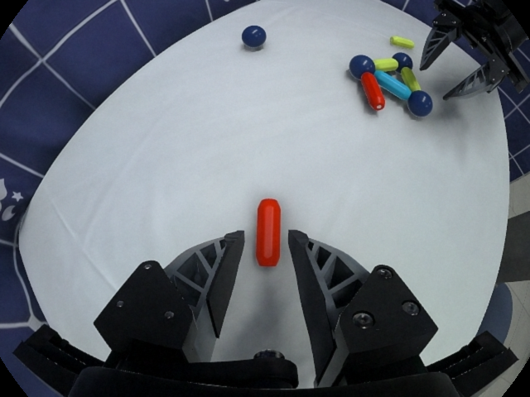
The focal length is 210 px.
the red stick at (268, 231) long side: 5.1 cm
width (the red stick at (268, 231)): 1.8 cm
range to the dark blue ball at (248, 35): 22.5 cm
